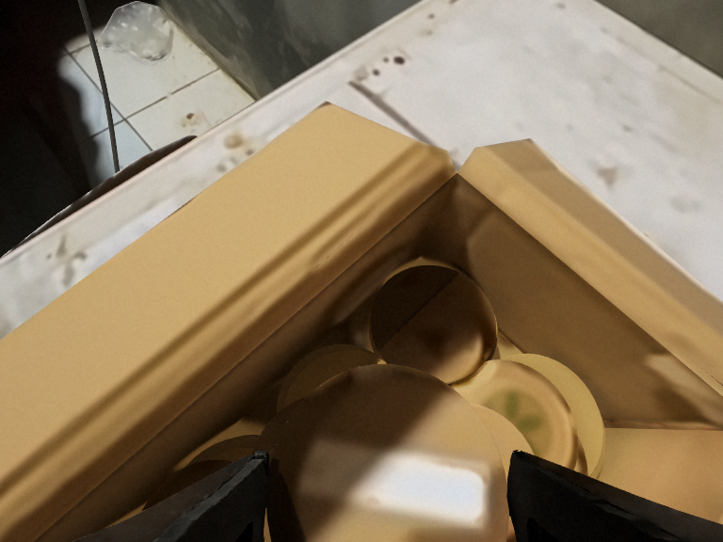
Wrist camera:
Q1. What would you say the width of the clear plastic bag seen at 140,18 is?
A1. 18.3 cm

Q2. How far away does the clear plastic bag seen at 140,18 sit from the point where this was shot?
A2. 106.1 cm

